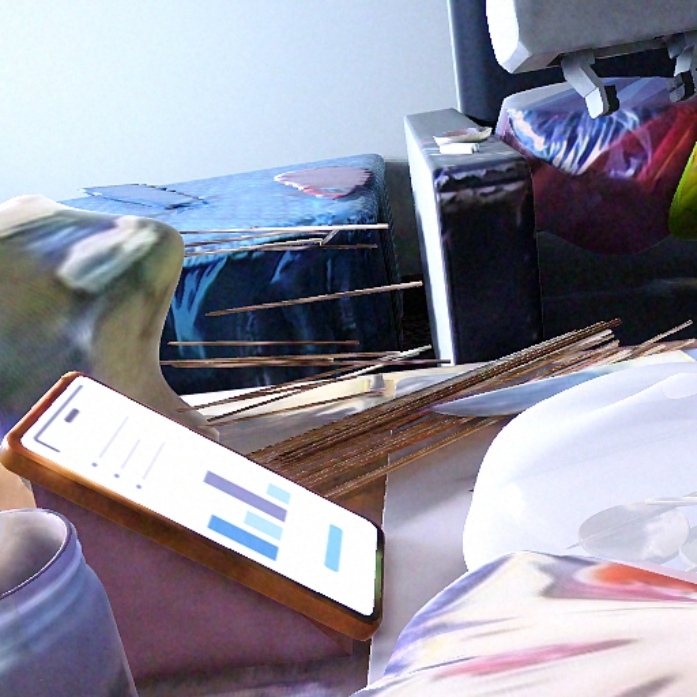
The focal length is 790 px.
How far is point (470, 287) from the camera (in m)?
0.845
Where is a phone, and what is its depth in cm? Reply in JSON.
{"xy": [97, 466], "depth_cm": 32.5}
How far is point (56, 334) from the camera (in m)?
0.440
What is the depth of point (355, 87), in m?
1.955
